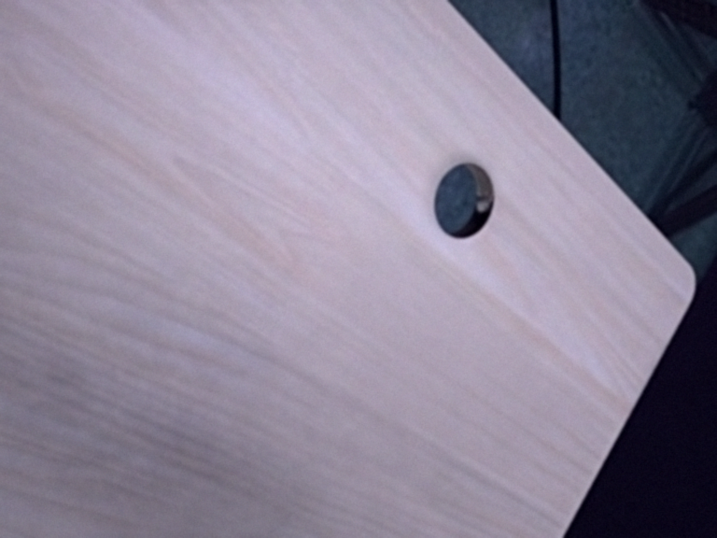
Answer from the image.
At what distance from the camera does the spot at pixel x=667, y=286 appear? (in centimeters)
Approximately 62.3 cm.
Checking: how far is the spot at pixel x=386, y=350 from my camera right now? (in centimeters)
Approximately 49.1 cm.
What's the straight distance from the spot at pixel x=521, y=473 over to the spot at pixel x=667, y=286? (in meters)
Approximately 0.191 m.
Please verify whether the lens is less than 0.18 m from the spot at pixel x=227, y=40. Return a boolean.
False
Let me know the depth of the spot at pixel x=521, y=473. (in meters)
Approximately 0.577 m.
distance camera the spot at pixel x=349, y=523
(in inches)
Approximately 19.8 in.
